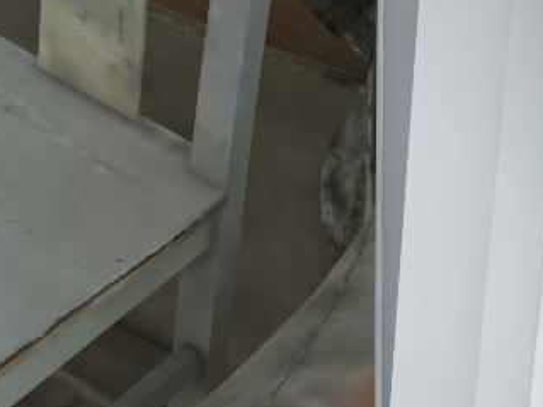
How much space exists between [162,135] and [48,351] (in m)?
0.202

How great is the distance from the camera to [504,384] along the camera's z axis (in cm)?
113.8

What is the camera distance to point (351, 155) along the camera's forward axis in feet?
7.424

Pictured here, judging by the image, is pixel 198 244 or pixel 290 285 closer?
pixel 198 244

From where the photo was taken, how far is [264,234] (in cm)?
238.1

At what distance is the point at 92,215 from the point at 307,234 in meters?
0.260

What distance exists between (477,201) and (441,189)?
0.015 m

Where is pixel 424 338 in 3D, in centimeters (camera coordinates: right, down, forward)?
(5.6, 4.9, 119.5)

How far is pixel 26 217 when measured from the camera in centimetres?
213.3

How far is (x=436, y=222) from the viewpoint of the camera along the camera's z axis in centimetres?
115.9

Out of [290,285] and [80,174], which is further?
[290,285]

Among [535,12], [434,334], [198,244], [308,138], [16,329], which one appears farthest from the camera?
[308,138]

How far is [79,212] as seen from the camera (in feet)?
7.024

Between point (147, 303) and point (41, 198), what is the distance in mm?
350

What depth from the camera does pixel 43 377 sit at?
2.089m

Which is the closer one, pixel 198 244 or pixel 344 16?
pixel 198 244

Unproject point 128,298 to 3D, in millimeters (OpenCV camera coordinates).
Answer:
(-93, 62, 2140)

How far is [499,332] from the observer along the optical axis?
1.126 meters

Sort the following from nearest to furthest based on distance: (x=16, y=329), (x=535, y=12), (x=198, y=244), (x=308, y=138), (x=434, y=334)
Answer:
(x=535, y=12) → (x=434, y=334) → (x=16, y=329) → (x=198, y=244) → (x=308, y=138)

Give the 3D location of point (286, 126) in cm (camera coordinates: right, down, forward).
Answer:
(1.1, -5.5, 234.7)

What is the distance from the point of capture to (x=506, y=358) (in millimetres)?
1130

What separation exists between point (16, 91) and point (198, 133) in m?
0.147

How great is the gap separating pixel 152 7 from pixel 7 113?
0.839 feet
